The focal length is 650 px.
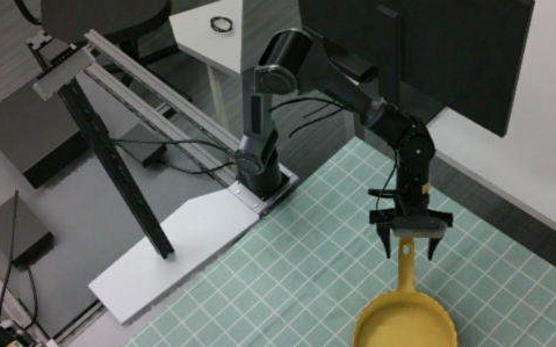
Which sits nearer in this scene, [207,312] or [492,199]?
[207,312]

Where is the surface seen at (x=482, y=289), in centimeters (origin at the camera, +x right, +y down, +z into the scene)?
(38.0, 21.6, 121.5)

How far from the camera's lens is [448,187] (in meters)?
2.237

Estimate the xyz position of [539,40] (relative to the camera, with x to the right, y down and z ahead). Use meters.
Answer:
(0.611, -0.312, 1.555)

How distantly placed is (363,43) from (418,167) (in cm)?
44.3

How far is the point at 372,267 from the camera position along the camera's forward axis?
1.275 meters

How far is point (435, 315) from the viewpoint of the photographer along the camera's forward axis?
1191 millimetres

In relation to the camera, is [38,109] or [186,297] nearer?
[186,297]

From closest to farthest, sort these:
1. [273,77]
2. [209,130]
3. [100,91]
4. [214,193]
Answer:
[273,77] → [214,193] → [209,130] → [100,91]

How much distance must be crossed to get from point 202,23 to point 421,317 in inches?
43.64

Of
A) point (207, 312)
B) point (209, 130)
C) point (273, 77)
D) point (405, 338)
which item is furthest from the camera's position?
point (209, 130)

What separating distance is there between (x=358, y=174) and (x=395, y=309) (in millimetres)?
322

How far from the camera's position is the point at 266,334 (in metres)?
1.223

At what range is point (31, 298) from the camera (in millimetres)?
1370

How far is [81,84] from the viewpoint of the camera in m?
1.743

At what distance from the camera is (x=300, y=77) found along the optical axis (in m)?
1.006

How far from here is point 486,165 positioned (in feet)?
4.504

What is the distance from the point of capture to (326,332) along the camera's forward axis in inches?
47.57

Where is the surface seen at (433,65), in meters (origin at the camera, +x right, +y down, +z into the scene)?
(0.306, -0.213, 1.300)

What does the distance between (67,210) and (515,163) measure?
3.276 ft

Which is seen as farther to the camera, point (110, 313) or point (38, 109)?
point (38, 109)

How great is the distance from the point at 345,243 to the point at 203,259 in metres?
0.293

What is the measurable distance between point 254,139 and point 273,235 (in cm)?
22.9
